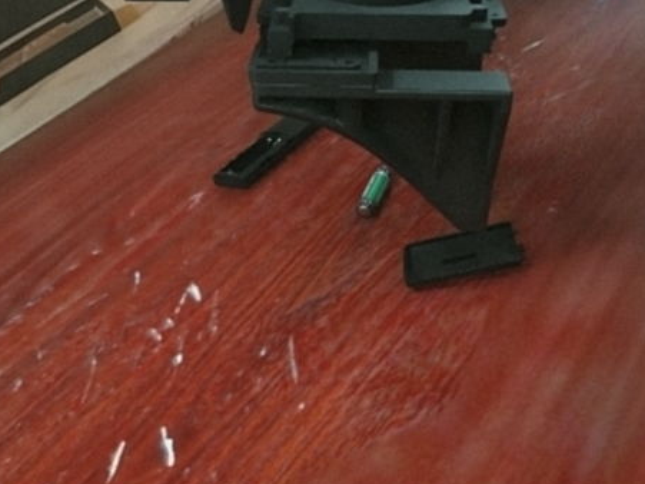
Q: When you look at this picture and think about how far things are from the camera, which would you say is nearer, the black remote control at pixel [295, 129] or the black battery cover at pixel [492, 245]?
A: the black battery cover
Q: When you look at this picture and think about how far things are from the camera, which would you say is nearer, the point at [517, 13] or the point at [312, 99]?
A: the point at [312, 99]
Q: is the camera less than 37 inches away from the point at [146, 206]
(Y/N)
A: Y
Q: Could you estimate how far the point at [588, 143] is from the camera? Roughly is fine.
A: 18 inches
